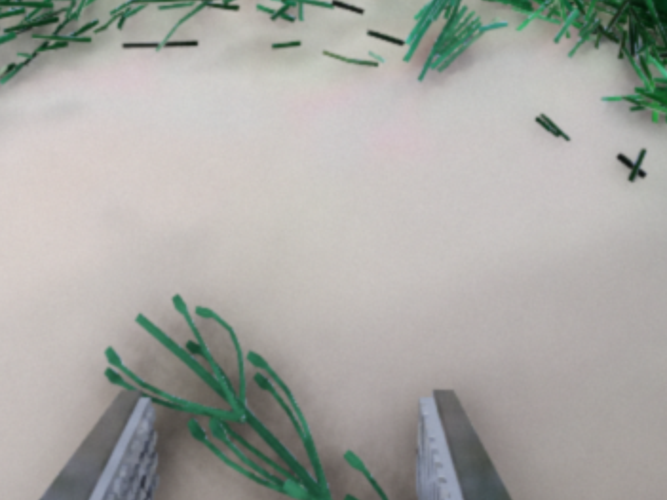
Prompt: Please report the distance between the lens and pixel <59, 434>. Tell me briefly.
Response: Roughly 170 mm.

Prompt: Identify the one closer to the camera: pixel <519, 139> or pixel <565, 388>. Answer in a sentence.
Response: Pretty sure it's pixel <565, 388>.

Prompt: How far away does pixel <610, 202> sit from the point where this was shot? Answer in a sentence.
Response: That's 202 mm.

Prompt: If I'm looking through this camera, how far away is pixel <189, 476>? Answer in a sentence.
Response: It's 167 mm away.

Prompt: Estimate the distance from the camera to pixel <563, 293>. Tell me briefly.
Response: 189 mm or so.

Prompt: What is the depth value of pixel <624, 132>? Answer in a sentence.
Response: It's roughly 214 mm from the lens.

Prompt: Now find how far pixel <610, 202> is from pixel <189, 476>. Tell me briefly.
Response: Roughly 132 mm.

